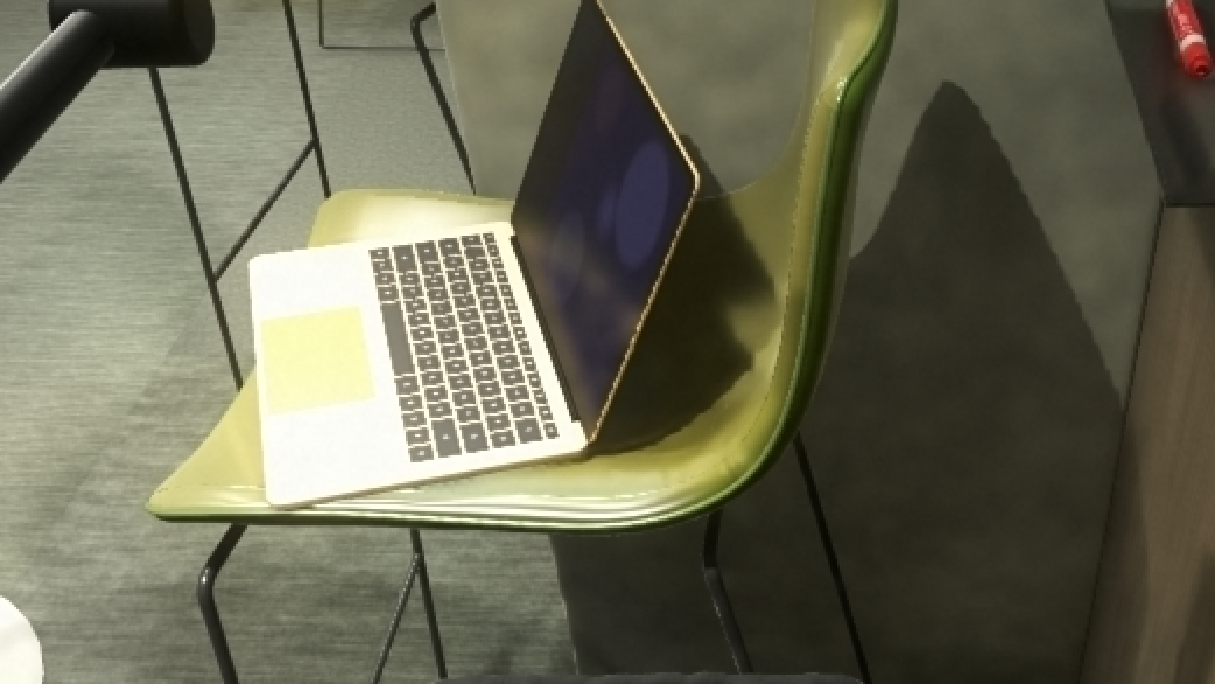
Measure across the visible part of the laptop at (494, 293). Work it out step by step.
Physical span ≈ 35.2 cm
Endpoints: (265, 480), (680, 144)
Span in the image = sqrt((680 - 265)^2 + (480 - 144)^2) = 534 px
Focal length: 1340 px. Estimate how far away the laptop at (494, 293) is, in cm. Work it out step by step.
Distance = focal length * physical span / span in the image = 1340 * 35.2 / 534 = 88.3 cm
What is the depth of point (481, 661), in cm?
179.6
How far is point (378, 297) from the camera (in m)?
1.04
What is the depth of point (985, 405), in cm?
136.5
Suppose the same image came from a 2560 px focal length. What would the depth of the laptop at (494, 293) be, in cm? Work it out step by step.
Distance = focal length * physical span / span in the image = 2560 * 35.2 / 534 = 168.7 cm
